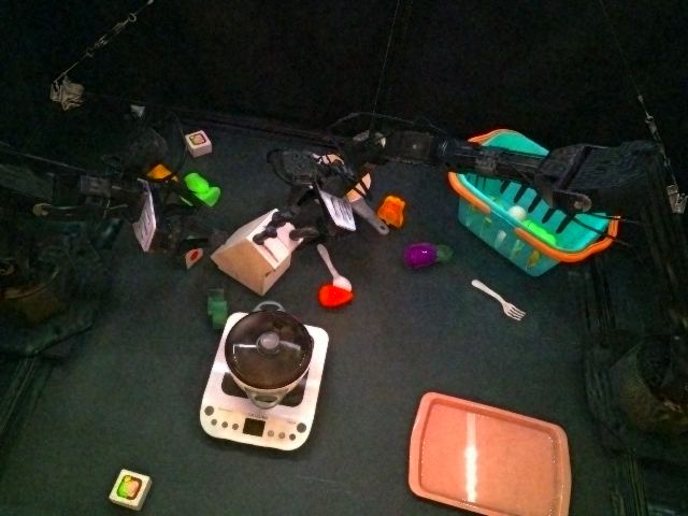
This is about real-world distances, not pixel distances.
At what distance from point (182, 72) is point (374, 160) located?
0.418 meters

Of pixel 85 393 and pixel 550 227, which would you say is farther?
pixel 550 227

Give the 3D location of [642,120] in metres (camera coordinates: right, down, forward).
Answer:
(0.520, -0.239, 1.008)

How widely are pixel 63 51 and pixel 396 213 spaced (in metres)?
0.662

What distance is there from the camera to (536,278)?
1.011 metres

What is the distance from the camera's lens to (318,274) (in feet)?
3.150

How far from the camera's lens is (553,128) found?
1.045 m

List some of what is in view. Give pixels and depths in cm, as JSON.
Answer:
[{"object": "purple toy eggplant", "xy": [444, 254], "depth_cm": 98.6}, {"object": "white knife block", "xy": [237, 257], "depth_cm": 87.7}, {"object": "pink tray", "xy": [450, 458], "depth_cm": 81.2}, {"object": "dark toy pot lid", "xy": [255, 346], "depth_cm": 76.4}]

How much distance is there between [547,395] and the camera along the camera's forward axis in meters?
0.888

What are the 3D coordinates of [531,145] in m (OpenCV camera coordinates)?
(0.330, -0.198, 1.018)

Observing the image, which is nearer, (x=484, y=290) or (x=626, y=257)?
(x=484, y=290)

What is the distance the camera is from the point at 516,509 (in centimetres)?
78.4

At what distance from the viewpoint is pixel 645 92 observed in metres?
0.962

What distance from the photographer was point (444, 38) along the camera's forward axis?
0.925m

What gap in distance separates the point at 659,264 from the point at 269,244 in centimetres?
50.8

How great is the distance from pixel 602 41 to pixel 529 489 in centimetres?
67.9

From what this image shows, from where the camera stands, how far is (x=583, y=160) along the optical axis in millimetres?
734

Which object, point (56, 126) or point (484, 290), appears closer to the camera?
point (484, 290)
